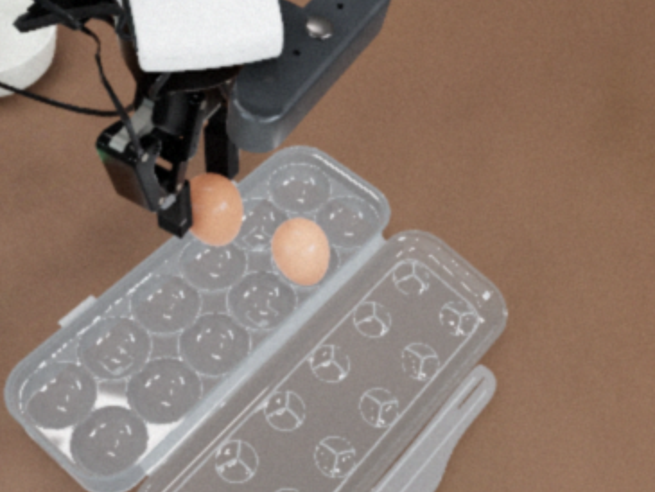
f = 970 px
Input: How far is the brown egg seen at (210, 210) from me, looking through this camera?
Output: 61.9 cm
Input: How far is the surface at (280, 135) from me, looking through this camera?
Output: 45.3 cm
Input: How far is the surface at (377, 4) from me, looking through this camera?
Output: 47.9 cm
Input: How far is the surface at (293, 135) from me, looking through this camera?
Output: 80.5 cm
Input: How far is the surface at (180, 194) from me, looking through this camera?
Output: 58.4 cm
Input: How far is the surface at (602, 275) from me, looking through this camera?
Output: 74.1 cm
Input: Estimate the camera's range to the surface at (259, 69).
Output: 44.2 cm
